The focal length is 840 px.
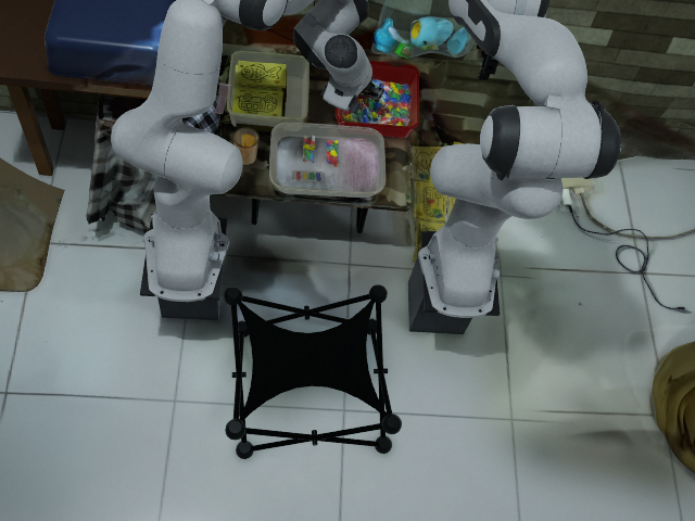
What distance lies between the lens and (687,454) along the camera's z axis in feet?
6.63

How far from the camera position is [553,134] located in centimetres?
127.7

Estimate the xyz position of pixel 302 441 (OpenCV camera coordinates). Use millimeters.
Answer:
(-100, 400, 1862)

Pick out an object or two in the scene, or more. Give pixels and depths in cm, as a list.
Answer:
- red tray (386, 70): 214.5 cm
- yellow fish card (252, 70): 209.1 cm
- folding stool (328, 359): 183.0 cm
- translucent rectangular tub (285, 128): 203.7 cm

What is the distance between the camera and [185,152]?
5.066 ft

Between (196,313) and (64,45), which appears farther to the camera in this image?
(196,313)

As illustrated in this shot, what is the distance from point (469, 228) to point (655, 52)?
75.0 cm

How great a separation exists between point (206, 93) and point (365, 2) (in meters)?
0.50

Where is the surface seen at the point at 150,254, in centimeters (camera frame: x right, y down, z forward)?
(-43.3, -1.3, 185.2)

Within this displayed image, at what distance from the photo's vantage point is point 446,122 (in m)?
2.32

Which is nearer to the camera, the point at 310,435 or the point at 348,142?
the point at 310,435

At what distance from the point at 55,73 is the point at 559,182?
106.0 centimetres

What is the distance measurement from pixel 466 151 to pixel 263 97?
0.66 m

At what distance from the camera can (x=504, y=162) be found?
129.7 cm

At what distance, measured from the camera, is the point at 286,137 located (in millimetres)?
2052

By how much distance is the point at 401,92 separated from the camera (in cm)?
213.4

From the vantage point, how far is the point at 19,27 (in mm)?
1813

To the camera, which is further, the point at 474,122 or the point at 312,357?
the point at 474,122
